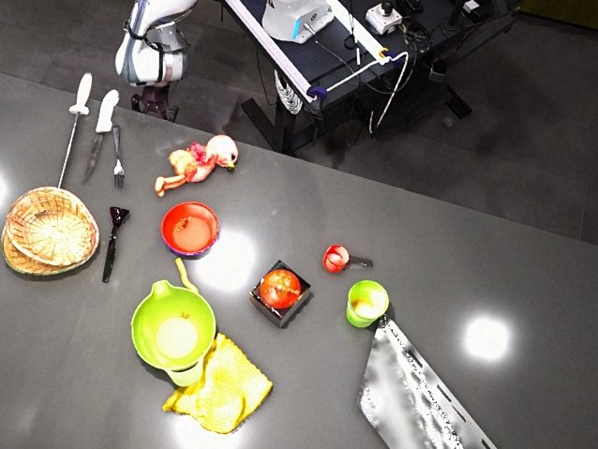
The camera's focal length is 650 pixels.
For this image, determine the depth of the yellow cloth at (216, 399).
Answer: 1.44m.
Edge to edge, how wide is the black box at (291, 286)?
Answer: 0.13m.
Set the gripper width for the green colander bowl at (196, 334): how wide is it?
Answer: 0.19m.
